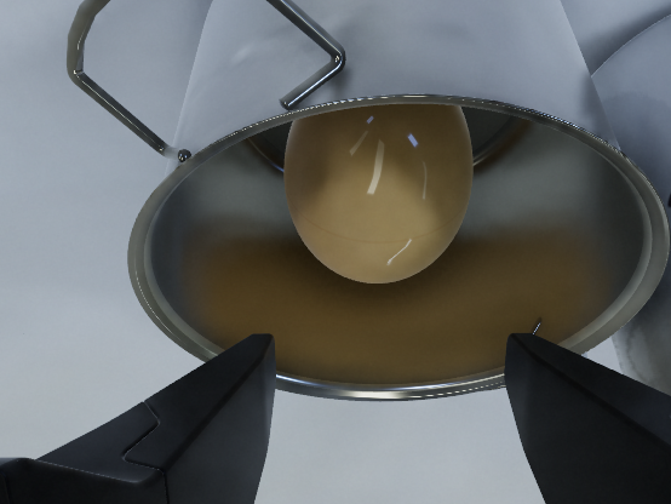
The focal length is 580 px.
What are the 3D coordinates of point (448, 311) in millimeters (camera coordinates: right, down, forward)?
(30, 16, 154)

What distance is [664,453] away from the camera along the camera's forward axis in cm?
6.3

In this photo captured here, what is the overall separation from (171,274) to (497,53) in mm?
74

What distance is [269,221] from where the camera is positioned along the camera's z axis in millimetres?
163

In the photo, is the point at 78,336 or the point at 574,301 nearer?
the point at 574,301

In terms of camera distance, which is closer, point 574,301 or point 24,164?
point 574,301

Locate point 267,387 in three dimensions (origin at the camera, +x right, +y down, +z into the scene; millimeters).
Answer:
(-12, 23, 99)

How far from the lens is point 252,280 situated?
0.148m

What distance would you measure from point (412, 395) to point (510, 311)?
0.105 feet

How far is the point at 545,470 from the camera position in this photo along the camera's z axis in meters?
0.091

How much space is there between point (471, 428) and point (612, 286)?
26.3cm

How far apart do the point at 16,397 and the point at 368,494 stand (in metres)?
0.281

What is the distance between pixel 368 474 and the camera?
43.4 centimetres

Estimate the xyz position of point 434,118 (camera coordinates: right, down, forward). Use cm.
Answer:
(2.0, -2.7, 11.8)

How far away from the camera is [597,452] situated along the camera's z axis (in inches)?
2.99

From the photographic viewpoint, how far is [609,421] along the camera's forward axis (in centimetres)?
7.3

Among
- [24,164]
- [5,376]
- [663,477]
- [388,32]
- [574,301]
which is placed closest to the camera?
[663,477]

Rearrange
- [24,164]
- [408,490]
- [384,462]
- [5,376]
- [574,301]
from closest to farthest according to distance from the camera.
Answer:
[574,301] → [24,164] → [5,376] → [384,462] → [408,490]

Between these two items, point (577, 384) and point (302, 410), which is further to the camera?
point (302, 410)

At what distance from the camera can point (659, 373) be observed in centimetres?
10.9

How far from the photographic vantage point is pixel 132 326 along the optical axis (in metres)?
0.259

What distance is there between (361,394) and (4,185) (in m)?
0.131

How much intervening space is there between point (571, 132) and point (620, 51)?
0.266 ft
